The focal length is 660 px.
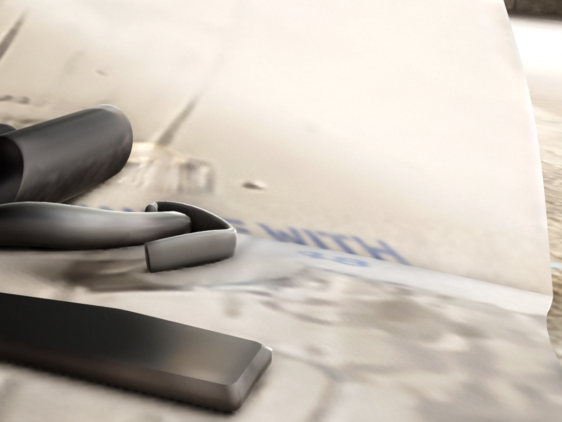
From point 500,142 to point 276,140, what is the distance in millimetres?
75

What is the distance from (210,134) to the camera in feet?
0.75

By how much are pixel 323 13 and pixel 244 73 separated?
5.6 centimetres

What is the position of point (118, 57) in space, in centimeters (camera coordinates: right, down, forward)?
(-6.5, -6.2, 26.6)

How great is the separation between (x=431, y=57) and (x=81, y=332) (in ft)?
0.62

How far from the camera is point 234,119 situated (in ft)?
0.77

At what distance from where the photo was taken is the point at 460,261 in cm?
19.1

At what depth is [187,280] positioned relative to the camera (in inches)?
5.73

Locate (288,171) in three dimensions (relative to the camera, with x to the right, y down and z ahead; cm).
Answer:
(0.3, -1.3, 21.4)

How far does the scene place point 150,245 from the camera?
0.15m

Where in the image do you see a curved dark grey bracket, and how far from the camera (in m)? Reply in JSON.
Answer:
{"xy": [174, 241], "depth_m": 0.149}

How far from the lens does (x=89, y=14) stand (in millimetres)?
287

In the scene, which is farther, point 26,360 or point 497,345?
point 497,345

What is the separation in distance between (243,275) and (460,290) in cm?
5.7

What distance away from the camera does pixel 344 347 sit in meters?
0.12

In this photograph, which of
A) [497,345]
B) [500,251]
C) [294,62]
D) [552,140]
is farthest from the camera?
[552,140]

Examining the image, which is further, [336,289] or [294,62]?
[294,62]

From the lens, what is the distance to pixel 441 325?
0.14m
